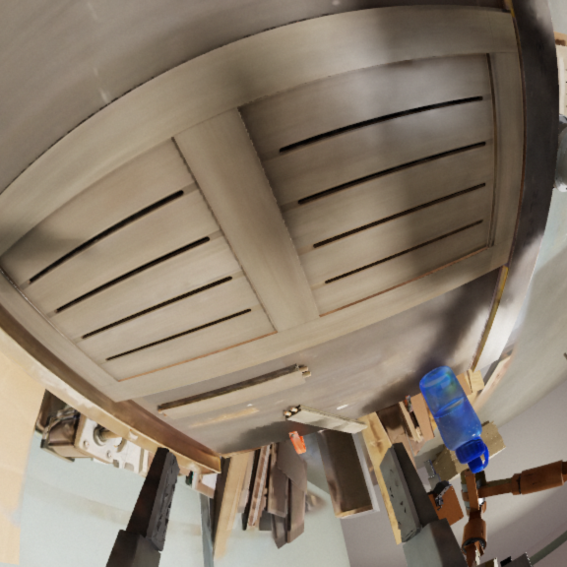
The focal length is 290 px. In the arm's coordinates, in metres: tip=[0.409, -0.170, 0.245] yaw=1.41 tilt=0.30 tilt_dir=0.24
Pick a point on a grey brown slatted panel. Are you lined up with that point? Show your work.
Grey brown slatted panel: pixel (201, 127)
Going straight down, the gripper lands at: (241, 208)
Error right in the image ≈ -0.033 m
Error up in the image ≈ 0.083 m
Image right, in the arm's axes = (cos(yaw), sin(yaw)) = (cos(1.41), sin(1.41)) = (0.160, 0.987)
Image up, in the arm's axes = (-sin(yaw), cos(yaw)) = (-0.987, 0.160)
Move = error right · image right + error up · image up = -0.033 · (0.160, 0.987) + 0.083 · (-0.987, 0.160) = (-0.087, -0.019) m
New position = tip + move = (0.409, -0.170) + (-0.087, -0.019) = (0.322, -0.189) m
Length of the move = √((-0.087)² + (-0.019)²) = 0.089 m
Lined up (within 0.02 m)? 0.089 ≥ 0.02, so no
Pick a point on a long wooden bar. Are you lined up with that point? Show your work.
Long wooden bar: pixel (230, 394)
Going straight down, the gripper lands at: (241, 208)
Error right in the image ≈ -0.038 m
Error up in the image ≈ -0.346 m
Image right, in the arm's axes = (cos(yaw), sin(yaw)) = (cos(1.41), sin(1.41)) = (0.160, 0.987)
Image up, in the arm's axes = (-sin(yaw), cos(yaw)) = (-0.987, 0.160)
Move = error right · image right + error up · image up = -0.038 · (0.160, 0.987) + (-0.346) · (-0.987, 0.160) = (0.335, -0.093) m
New position = tip + move = (0.409, -0.170) + (0.335, -0.093) = (0.744, -0.263) m
Length of the move = √(0.335² + (-0.093)²) = 0.348 m
Lined up (within 0.02 m)? 0.348 ≥ 0.02, so no
